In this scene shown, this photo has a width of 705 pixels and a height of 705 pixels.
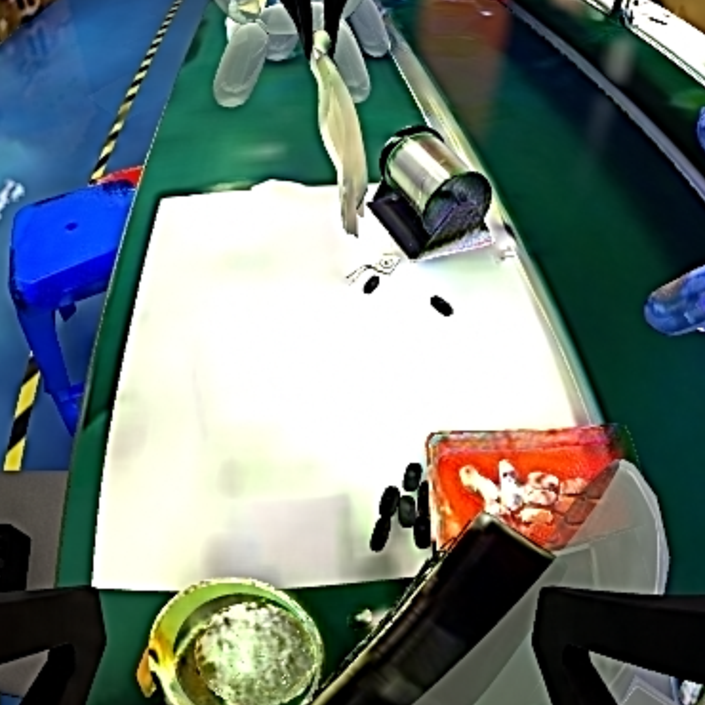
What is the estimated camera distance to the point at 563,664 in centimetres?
7.9

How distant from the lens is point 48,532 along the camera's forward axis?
32.61 inches

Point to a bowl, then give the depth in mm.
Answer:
(241,677), 220 mm

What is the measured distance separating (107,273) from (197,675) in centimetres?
85.6

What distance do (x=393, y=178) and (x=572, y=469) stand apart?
0.910 ft

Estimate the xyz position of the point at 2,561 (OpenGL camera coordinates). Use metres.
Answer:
(-0.594, -0.366, -0.700)

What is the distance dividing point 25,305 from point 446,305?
85.9 cm

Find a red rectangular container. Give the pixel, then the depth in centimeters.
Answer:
(582, 446), 33.7 centimeters

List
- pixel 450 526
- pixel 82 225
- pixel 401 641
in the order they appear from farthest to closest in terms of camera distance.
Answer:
pixel 82 225 → pixel 450 526 → pixel 401 641

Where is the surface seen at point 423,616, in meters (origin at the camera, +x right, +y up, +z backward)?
(0.029, -0.104, -0.186)

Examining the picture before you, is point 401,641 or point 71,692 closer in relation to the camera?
point 71,692

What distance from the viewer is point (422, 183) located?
397 mm

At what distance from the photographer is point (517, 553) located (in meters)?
0.199

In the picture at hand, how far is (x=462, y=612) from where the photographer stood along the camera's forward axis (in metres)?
0.185

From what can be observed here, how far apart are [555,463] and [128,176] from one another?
1719 mm

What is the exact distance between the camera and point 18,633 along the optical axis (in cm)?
5.8

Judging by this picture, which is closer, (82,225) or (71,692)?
(71,692)

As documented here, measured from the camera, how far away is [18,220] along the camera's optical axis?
0.975 m

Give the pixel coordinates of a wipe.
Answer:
[334, 115]

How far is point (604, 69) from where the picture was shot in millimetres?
788

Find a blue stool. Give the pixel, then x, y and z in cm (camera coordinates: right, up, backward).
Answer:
(44, 233), at (-65.1, 25.2, -94.6)
